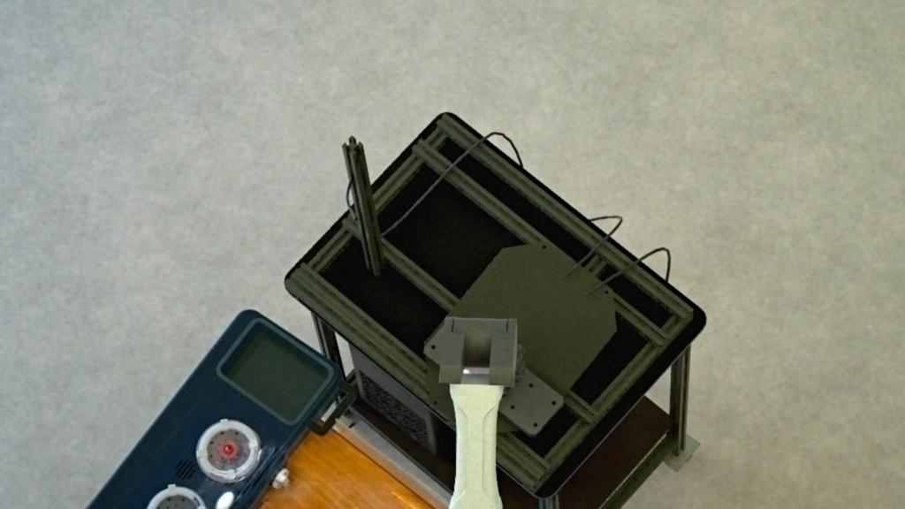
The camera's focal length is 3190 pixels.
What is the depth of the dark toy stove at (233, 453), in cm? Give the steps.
Real span ≈ 18.4 cm
Edges: (168, 403), (273, 484)
Span in pixels = √((273 − 168)² + (484 − 403)²) = 133 px
Depth = focal length × real span / span in pixels = 3190 × 18.4 / 133 = 441.3 cm
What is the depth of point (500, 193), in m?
4.536
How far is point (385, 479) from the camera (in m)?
4.351
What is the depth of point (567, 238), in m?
4.506
